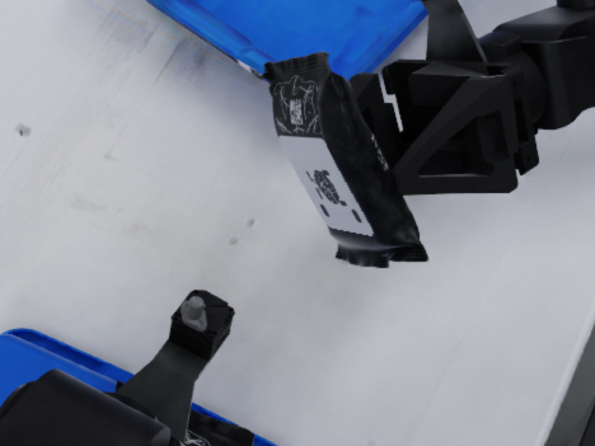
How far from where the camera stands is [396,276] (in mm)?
883

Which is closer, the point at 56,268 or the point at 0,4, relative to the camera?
the point at 56,268

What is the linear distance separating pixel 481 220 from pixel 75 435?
46.6 cm

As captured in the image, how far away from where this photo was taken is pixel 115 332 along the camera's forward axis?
0.872 metres

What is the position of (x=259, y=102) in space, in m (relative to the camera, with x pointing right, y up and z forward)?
(-0.030, 0.096, 0.954)

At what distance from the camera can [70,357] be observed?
86.0 centimetres

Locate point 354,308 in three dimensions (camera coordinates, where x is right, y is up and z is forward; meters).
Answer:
(0.041, -0.062, 0.873)

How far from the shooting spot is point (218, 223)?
908 millimetres

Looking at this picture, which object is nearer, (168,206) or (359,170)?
(359,170)

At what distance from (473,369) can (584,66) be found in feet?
0.780

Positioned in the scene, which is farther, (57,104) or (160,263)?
(57,104)

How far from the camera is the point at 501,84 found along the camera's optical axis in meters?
0.655

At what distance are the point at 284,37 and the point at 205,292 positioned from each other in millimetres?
392

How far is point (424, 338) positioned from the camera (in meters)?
0.861

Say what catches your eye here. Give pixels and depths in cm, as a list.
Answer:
- black packet (336, 137): 62.1 cm

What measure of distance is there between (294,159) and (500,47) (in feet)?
0.494

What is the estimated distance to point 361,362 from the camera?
85.5 cm

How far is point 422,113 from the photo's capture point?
0.743 m
